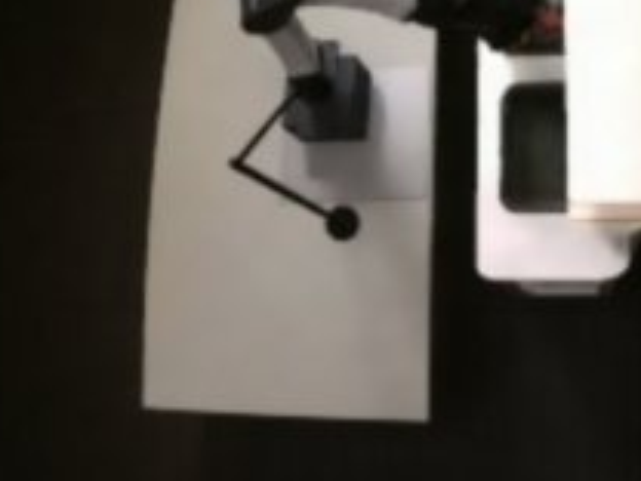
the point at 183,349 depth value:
5.2 ft
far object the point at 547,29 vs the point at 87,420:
the point at 87,420
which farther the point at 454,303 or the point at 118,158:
the point at 118,158
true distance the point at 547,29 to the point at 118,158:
4.6 ft
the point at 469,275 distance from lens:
6.0 ft
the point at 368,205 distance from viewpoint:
4.9 ft
